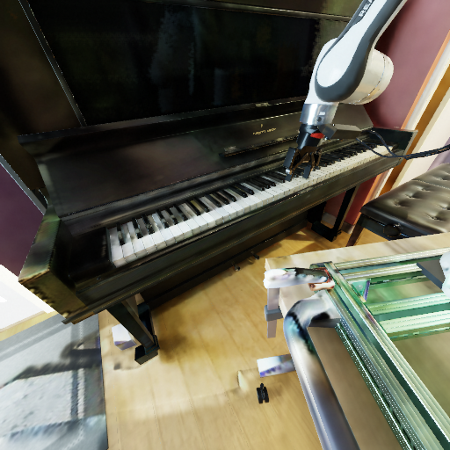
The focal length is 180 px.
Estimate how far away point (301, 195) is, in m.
0.599
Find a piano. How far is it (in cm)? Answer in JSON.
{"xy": [129, 149], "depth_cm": 50.4}
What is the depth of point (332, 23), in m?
0.694
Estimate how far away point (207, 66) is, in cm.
55.1
